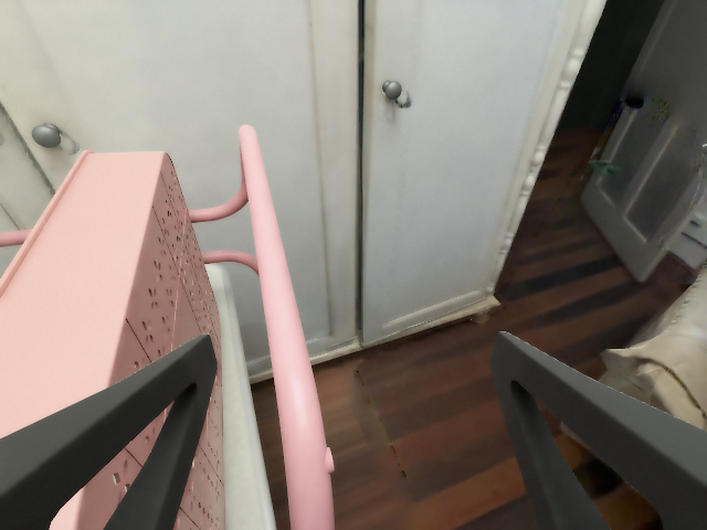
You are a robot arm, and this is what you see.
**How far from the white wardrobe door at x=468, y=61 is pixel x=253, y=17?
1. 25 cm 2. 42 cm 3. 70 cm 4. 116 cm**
2. 42 cm

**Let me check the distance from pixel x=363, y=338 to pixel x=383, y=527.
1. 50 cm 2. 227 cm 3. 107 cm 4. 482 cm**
1. 50 cm

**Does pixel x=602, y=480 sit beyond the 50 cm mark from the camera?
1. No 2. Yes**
2. Yes

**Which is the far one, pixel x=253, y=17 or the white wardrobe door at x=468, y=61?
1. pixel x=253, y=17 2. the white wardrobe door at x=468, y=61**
2. the white wardrobe door at x=468, y=61

